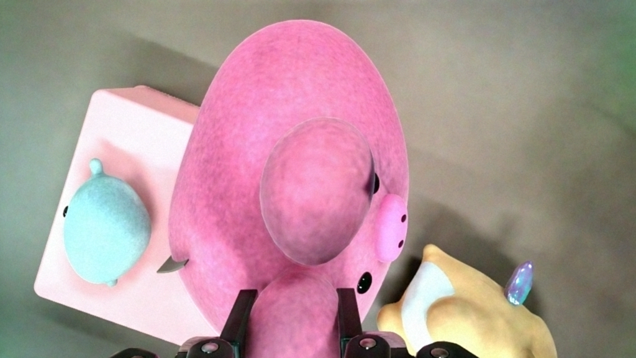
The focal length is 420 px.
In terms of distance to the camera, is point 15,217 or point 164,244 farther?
point 15,217

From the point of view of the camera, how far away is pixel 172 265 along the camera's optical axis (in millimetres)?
198

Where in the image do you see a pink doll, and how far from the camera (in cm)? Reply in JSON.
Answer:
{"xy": [311, 181], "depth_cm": 10.4}

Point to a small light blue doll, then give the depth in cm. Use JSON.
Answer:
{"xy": [110, 234], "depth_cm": 34.7}

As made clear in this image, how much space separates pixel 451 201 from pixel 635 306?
0.28 m

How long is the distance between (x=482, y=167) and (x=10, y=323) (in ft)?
2.05

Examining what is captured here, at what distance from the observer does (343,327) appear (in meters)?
0.13

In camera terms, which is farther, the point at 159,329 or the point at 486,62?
the point at 486,62

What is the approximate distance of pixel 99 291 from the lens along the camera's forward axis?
41.7cm

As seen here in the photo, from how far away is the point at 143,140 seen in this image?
15.58 inches

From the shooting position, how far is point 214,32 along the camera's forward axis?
0.48m

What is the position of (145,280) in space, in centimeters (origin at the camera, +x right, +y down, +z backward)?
(-17.2, 10.1, -41.6)

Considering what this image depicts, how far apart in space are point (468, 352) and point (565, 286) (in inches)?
20.18

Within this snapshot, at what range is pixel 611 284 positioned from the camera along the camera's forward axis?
0.53 m

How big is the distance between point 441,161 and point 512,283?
0.514 ft

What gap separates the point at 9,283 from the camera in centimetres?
52.2

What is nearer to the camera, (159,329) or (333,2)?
(159,329)

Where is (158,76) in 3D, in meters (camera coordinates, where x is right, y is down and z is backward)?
(-0.187, -0.120, -0.488)

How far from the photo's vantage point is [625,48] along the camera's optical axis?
48.7 cm
